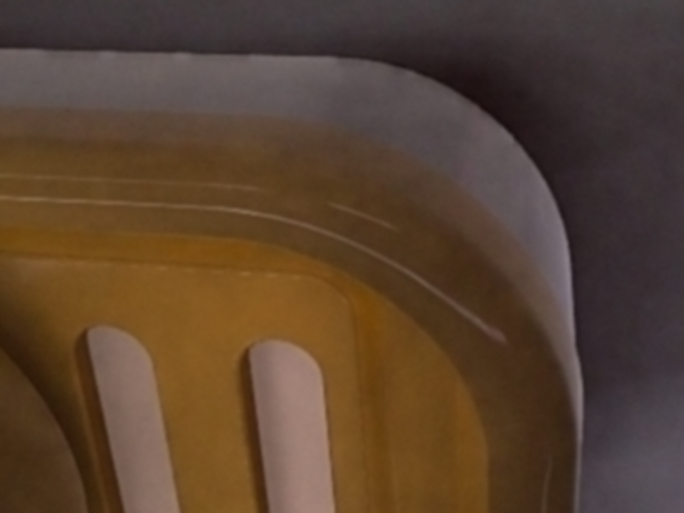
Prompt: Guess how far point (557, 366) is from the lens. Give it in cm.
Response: 6.3 cm

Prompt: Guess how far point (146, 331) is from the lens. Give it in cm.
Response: 10.1 cm

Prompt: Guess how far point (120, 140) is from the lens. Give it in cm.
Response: 6.5 cm

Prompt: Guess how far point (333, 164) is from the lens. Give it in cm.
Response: 6.1 cm

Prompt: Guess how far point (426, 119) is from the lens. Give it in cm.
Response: 7.4 cm

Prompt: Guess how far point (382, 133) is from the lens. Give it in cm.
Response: 6.8 cm

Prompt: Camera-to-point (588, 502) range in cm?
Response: 12.7 cm

